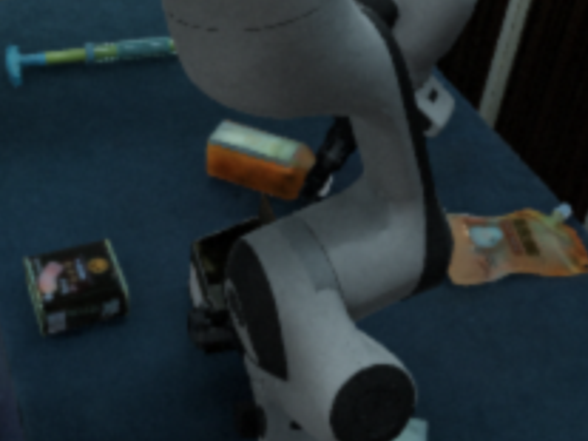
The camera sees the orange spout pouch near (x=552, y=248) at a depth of 1.137 metres.
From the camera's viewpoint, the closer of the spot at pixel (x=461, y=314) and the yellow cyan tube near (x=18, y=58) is the spot at pixel (x=461, y=314).
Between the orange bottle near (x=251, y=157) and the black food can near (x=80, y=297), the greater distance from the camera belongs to the orange bottle.
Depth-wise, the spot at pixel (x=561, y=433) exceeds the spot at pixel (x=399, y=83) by 0.346 metres.
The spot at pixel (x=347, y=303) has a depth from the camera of 0.694 metres.
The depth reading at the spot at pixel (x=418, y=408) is 0.966 metres.
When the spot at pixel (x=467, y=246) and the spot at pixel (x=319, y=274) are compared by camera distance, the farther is the spot at pixel (x=467, y=246).
